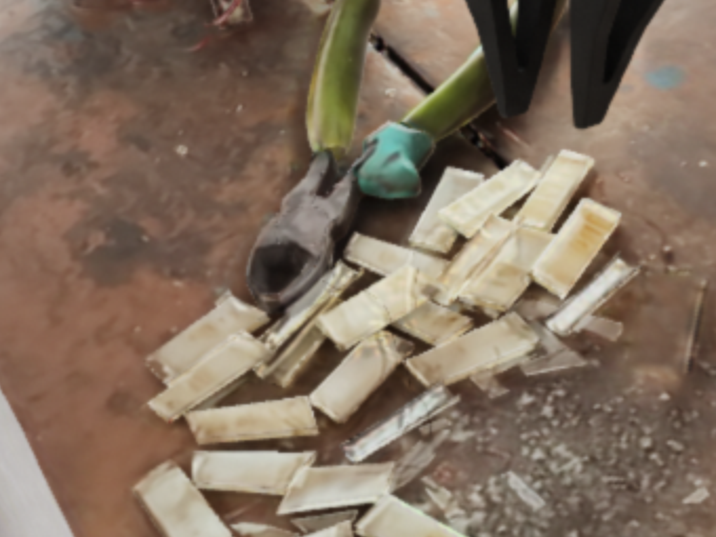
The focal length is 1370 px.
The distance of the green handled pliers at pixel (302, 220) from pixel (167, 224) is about 6 cm.
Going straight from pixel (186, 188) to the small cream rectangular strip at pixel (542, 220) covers 14 cm.
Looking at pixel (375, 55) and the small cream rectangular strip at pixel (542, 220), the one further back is pixel (375, 55).
